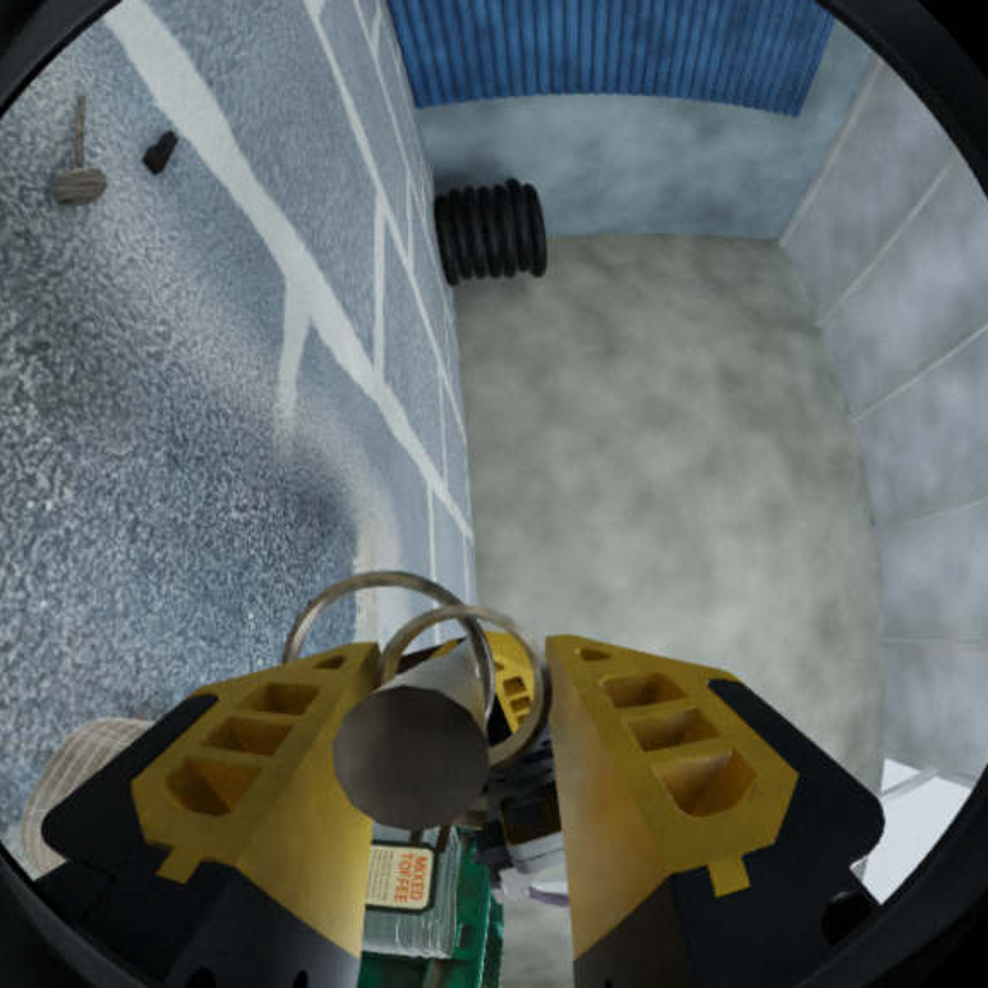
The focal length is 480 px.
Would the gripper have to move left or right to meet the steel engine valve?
left

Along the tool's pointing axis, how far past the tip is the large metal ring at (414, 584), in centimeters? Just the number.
1.5

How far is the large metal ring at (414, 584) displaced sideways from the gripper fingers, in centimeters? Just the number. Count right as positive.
-1.0

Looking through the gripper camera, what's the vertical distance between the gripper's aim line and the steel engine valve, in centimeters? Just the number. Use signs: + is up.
14.9

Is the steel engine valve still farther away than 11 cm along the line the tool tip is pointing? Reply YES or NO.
YES

